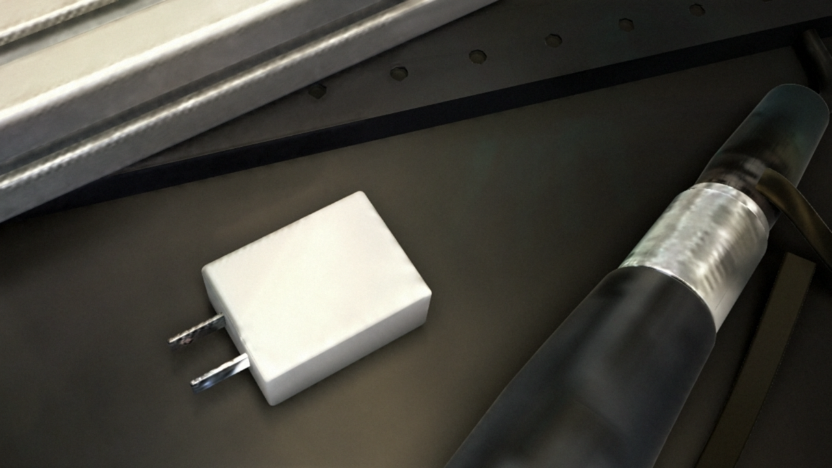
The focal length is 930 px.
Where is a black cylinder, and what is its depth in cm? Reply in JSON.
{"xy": [650, 354], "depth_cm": 21.7}
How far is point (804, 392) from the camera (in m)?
0.26
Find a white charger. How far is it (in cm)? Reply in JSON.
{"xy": [296, 331], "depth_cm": 22.9}
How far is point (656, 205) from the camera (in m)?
0.28
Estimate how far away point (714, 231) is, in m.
0.24
